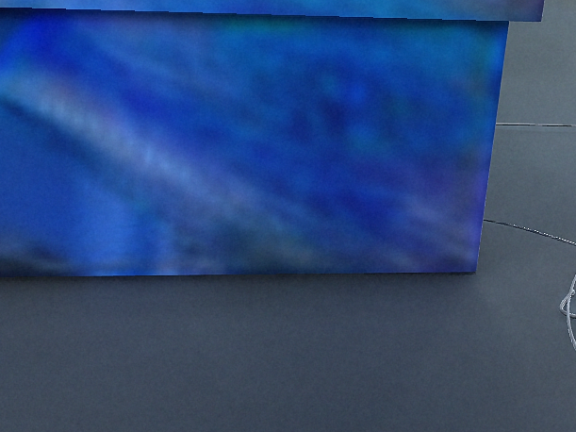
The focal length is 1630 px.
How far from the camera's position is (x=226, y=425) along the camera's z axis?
0.349m

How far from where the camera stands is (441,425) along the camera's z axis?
0.357m

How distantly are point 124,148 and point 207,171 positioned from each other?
0.073 ft

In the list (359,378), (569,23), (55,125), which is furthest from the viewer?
(569,23)

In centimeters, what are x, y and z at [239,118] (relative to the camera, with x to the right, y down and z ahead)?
(-1.2, -2.5, 41.2)

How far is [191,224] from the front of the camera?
1.375 ft

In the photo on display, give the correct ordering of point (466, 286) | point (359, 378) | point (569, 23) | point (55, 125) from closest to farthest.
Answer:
1. point (359, 378)
2. point (55, 125)
3. point (466, 286)
4. point (569, 23)

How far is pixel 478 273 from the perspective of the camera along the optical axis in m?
0.443

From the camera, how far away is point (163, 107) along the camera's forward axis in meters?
0.406

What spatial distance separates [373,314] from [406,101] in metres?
0.056

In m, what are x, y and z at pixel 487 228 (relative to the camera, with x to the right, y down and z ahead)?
(0.058, 0.004, 0.477)

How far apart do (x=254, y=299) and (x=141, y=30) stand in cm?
7.3

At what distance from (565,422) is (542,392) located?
0.047 feet

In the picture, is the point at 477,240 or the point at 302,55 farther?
the point at 477,240

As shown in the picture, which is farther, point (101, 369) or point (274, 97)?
point (274, 97)

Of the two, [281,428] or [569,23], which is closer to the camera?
[281,428]

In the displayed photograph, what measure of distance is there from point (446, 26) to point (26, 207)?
0.116 m

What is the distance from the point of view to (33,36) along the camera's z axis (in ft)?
1.288

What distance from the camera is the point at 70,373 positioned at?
36.7cm

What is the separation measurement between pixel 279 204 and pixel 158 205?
32mm

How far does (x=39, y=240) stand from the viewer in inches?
16.21

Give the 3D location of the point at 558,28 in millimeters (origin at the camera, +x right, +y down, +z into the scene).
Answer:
(120, -83, 725)

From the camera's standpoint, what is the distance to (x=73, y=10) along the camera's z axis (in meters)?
0.392
